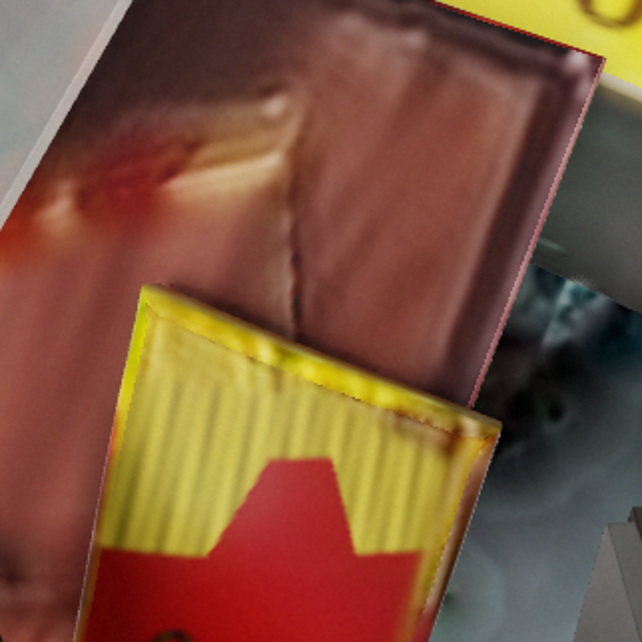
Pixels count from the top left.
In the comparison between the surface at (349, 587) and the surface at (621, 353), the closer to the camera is the surface at (349, 587).
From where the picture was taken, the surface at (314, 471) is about 0.15 metres away.
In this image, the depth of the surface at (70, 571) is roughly 0.17 metres.
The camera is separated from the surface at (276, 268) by 0.16 metres.
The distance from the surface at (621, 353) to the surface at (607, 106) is 0.62 metres.
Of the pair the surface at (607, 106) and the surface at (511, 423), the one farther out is the surface at (511, 423).
